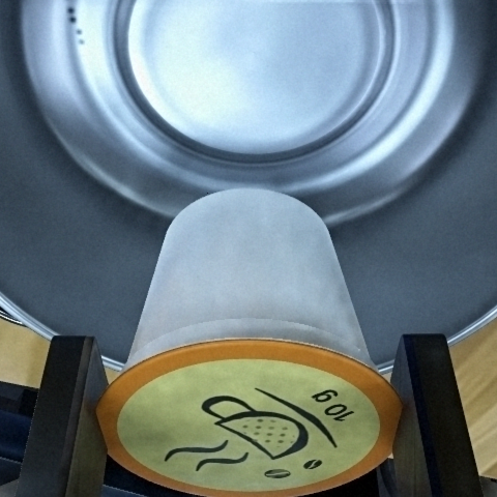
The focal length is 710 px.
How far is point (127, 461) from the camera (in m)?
0.12
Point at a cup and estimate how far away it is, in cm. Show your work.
Location: (225, 417)
Edges: (144, 307), (400, 412)
Apparent size = sqrt((400 - 144)^2 + (412 - 307)^2) = 277 px
Actual size: about 4.5 cm
Depth = focal length * actual size / apparent size = 710 * 4.5 / 277 = 11.5 cm
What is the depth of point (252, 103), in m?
0.18
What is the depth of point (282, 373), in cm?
10.5
